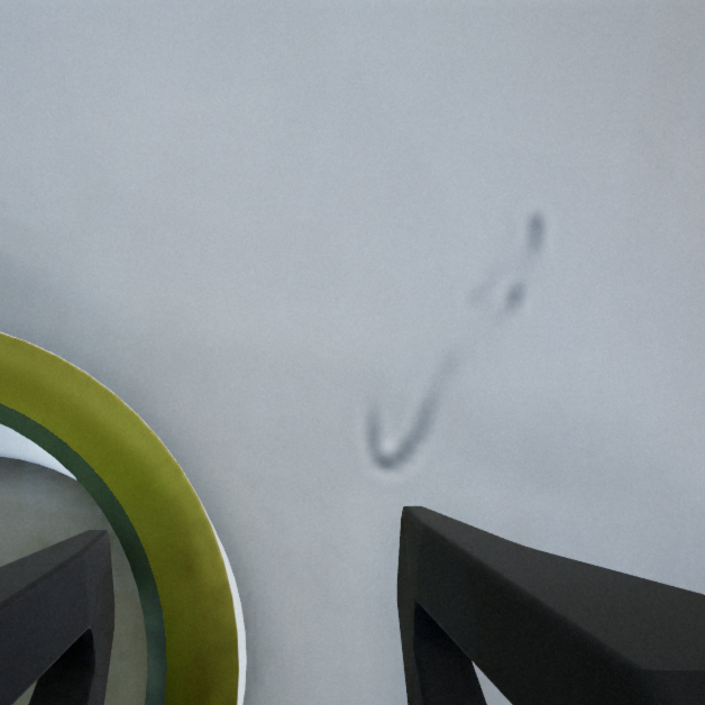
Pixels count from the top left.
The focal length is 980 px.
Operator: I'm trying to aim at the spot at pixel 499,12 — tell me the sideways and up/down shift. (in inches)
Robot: 2.0 inches to the right, 2.6 inches up
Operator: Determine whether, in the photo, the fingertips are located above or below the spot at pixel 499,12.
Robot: below
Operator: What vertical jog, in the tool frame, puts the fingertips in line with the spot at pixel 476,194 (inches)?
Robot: 1.2 inches up
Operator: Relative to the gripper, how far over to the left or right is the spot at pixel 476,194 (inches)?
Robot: 1.7 inches to the right
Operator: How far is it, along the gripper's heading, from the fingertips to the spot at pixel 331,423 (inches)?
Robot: 2.5 inches
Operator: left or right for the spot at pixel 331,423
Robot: right
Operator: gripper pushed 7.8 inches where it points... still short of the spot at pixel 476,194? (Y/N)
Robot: N
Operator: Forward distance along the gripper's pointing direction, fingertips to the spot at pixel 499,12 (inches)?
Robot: 4.5 inches
